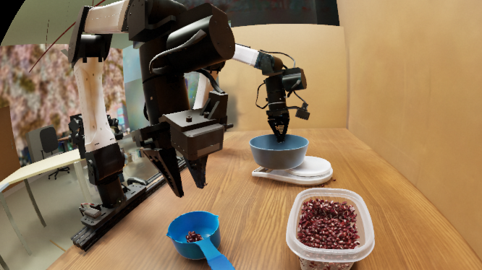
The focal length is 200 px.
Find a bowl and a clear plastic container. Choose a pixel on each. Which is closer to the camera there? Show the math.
Bowl: pixel (291, 147), depth ~ 61.5 cm
Clear plastic container: pixel (339, 195), depth ~ 32.6 cm
Compare the depths: 32.6 < 61.5
Answer: clear plastic container
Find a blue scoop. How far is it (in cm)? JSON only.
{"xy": [197, 250], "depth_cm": 26.1}
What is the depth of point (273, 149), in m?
0.63
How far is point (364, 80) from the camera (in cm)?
82.3
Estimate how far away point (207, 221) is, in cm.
33.6
